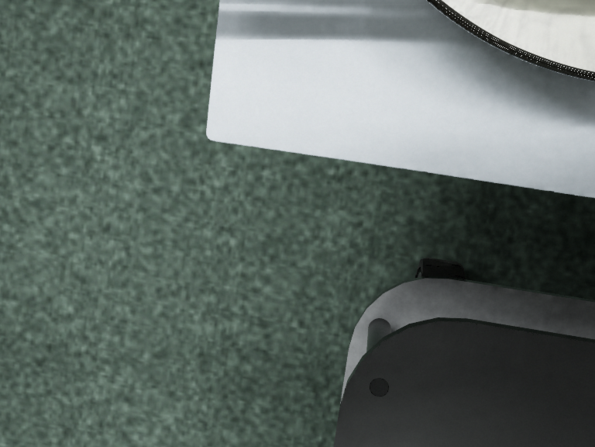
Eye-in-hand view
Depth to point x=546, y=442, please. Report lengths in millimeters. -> approx. 463 mm
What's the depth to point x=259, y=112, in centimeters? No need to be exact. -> approx. 22 cm
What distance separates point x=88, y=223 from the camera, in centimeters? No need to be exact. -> approx. 90 cm
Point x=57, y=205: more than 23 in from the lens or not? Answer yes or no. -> yes
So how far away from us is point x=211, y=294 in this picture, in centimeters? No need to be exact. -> approx. 90 cm
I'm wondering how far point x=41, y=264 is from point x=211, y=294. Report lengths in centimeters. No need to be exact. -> approx. 22 cm
